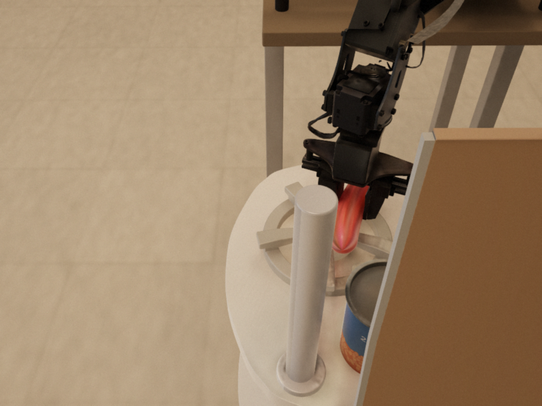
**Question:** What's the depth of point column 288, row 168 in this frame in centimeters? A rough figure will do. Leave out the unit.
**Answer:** 61

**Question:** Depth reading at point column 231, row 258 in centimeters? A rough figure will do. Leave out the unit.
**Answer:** 52

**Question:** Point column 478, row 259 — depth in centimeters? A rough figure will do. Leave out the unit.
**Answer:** 20

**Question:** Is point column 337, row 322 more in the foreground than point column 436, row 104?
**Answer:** Yep.

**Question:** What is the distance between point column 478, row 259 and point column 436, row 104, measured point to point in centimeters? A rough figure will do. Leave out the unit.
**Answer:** 100

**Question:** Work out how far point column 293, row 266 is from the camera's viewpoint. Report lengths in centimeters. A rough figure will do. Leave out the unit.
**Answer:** 32

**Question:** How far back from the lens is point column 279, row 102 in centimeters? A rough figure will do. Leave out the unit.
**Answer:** 86

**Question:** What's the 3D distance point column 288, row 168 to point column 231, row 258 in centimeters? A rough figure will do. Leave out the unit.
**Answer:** 14

